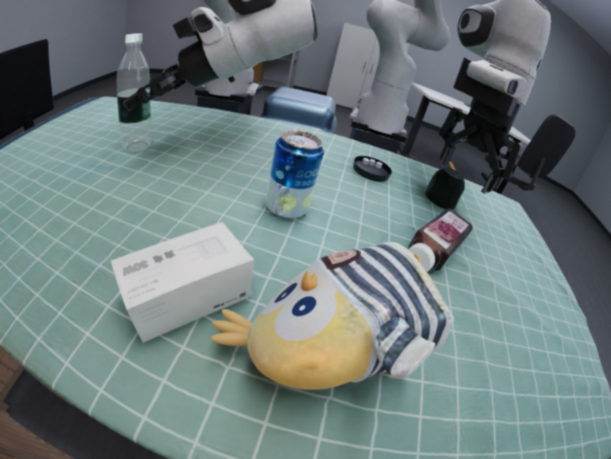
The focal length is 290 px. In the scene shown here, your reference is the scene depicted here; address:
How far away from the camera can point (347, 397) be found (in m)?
0.228

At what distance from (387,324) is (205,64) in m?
0.422

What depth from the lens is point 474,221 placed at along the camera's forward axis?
0.523 metres

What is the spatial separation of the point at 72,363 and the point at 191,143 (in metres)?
0.460

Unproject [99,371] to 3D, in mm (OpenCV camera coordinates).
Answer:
(-184, 127, 187)

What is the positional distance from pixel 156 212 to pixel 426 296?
1.141ft

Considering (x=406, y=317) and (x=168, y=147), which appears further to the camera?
(x=168, y=147)

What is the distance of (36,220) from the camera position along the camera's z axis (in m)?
0.289

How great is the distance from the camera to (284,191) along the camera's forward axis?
37.1 centimetres

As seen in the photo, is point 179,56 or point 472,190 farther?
point 472,190

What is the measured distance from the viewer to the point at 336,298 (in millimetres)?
194

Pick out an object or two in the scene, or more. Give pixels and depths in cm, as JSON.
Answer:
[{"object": "black round dice tray", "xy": [364, 173], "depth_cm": 54.3}, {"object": "black dice cup", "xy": [446, 183], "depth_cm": 50.7}, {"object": "yellow plush toy", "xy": [404, 320], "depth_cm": 18.4}, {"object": "dark reddish-brown juice bottle", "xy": [448, 222], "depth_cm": 41.7}, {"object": "white box", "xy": [177, 268], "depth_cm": 23.0}]

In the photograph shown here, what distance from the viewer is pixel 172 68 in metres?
0.382

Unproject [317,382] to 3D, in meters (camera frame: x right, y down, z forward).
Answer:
(0.008, 0.097, 0.164)

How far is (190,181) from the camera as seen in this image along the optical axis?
431 mm

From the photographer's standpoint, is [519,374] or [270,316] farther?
[519,374]

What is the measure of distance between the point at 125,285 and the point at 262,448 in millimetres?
174

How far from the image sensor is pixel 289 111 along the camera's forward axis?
0.832m
